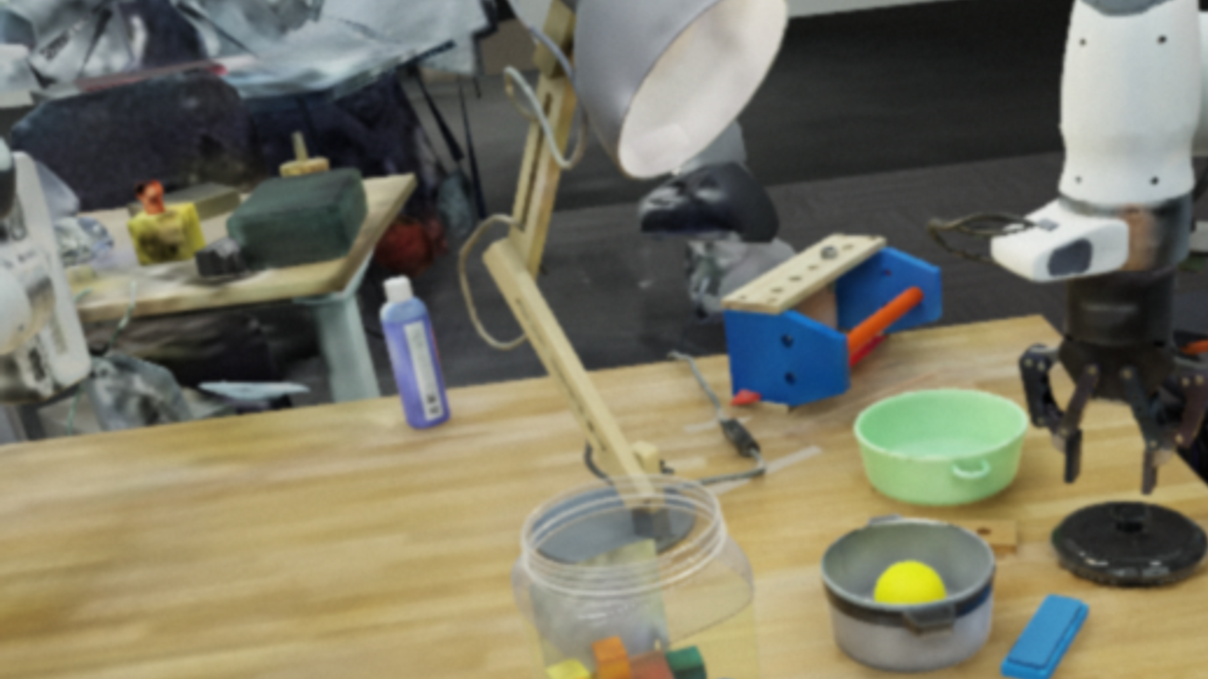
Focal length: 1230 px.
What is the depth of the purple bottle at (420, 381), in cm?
134.6
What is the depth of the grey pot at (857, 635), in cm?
85.9
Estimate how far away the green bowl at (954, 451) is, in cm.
107.5
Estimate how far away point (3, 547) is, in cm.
119.8
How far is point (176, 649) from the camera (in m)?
0.992
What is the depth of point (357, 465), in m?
1.290
